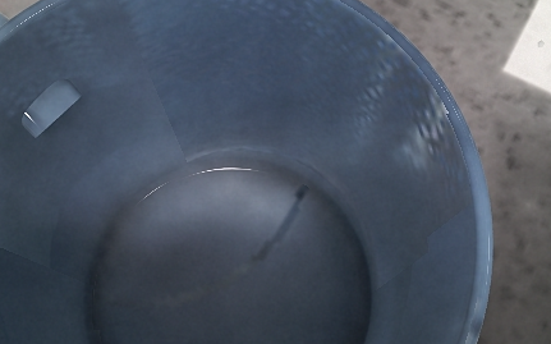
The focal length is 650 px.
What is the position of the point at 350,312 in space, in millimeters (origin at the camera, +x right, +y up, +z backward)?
(16, -29, -136)

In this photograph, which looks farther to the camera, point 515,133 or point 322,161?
point 515,133

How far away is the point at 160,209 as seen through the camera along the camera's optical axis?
5.60 inches

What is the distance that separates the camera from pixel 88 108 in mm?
106

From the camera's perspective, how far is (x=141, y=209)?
14.2cm

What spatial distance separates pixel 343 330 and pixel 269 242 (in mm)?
24

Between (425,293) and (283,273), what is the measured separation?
0.163 ft

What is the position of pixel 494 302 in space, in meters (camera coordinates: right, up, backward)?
(0.047, -0.028, -0.141)

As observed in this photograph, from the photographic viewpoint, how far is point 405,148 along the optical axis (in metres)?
0.095

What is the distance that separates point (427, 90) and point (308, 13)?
2.0 centimetres

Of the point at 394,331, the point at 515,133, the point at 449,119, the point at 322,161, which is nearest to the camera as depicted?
the point at 449,119

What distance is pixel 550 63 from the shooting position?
158mm

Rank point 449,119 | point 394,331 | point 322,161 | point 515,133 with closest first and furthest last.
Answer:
1. point 449,119
2. point 394,331
3. point 322,161
4. point 515,133

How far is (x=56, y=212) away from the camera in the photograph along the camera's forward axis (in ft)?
0.381

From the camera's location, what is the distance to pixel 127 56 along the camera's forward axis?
10.0 centimetres

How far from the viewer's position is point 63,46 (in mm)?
91

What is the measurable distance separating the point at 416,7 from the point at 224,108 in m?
0.067

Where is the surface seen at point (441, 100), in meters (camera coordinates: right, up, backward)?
(0.020, 0.009, -0.080)

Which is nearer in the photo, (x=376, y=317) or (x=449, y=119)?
(x=449, y=119)

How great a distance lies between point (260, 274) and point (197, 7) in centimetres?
6.4

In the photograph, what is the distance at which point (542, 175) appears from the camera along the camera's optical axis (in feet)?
0.491
